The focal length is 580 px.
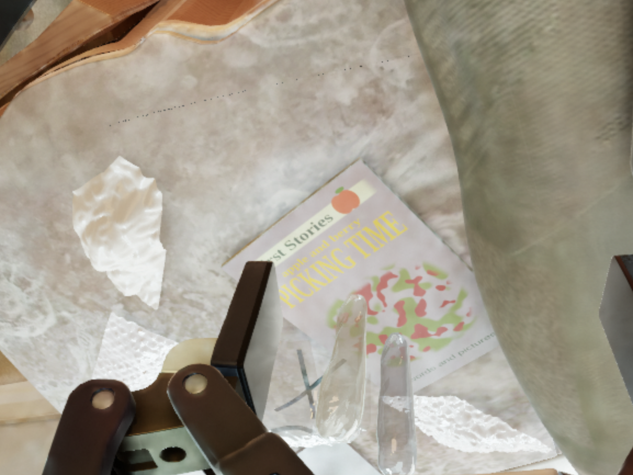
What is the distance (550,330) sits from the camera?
1.111ft

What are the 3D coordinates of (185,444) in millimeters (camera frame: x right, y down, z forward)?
(-27, 41, 108)

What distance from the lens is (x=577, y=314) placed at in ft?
1.03

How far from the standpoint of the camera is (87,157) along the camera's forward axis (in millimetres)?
422

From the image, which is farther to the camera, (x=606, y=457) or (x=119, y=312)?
(x=119, y=312)

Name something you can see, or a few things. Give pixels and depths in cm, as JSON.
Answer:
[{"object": "bubble wrap", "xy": [474, 434], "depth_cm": 56.6}]

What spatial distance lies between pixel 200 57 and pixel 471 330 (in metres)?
0.32

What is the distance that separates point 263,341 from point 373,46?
27.1 centimetres

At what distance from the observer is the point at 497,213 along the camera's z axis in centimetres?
31.9

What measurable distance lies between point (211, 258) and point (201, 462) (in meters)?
0.36

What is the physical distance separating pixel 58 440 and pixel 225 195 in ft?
1.13

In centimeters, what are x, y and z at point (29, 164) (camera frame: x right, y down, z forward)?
(-23.7, -5.4, 43.0)

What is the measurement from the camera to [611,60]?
207 mm

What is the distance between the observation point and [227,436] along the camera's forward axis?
9.6cm

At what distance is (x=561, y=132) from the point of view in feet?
0.80

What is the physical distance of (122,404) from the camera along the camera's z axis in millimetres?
104
